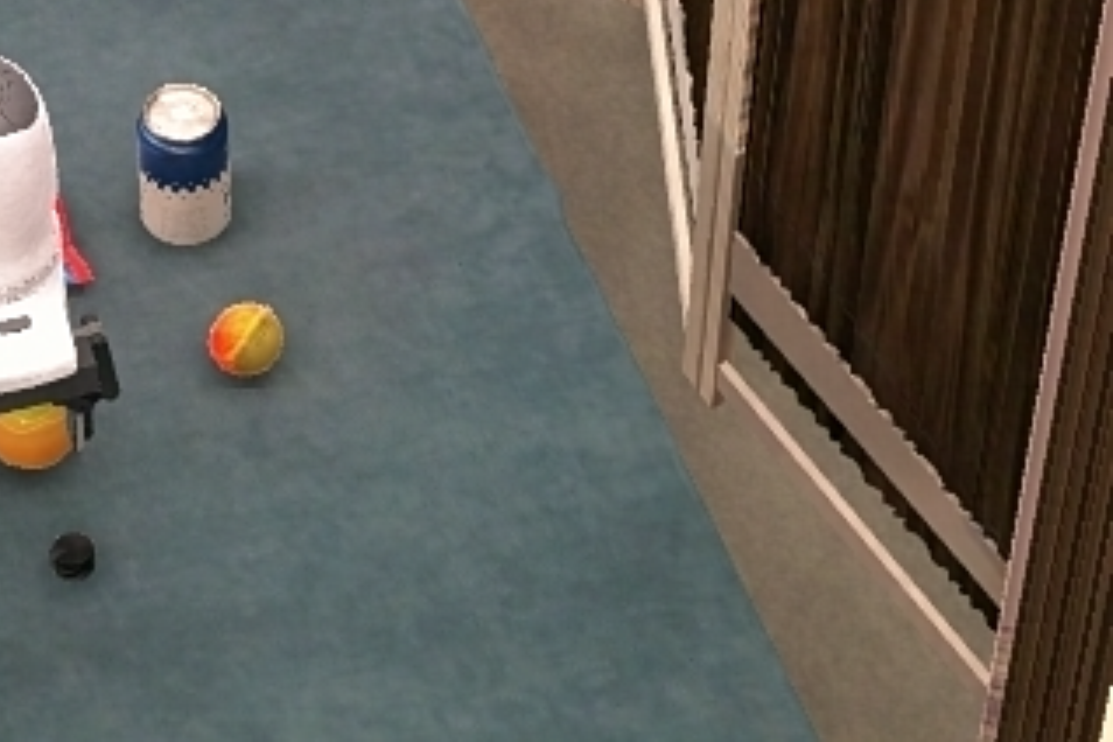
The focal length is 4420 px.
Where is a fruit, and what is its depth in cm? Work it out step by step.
Location: (253, 337)
Edge pixels: (210, 339), (283, 339)
Size in pixels = 283 - 210 = 73 px
Physical size ≈ 5.2 cm
Distance = focal length · physical size / size in pixels = 4420 · 5.2 / 73 = 314.8 cm
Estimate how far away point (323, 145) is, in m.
3.290
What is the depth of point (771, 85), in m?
3.689
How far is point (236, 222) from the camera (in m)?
3.238
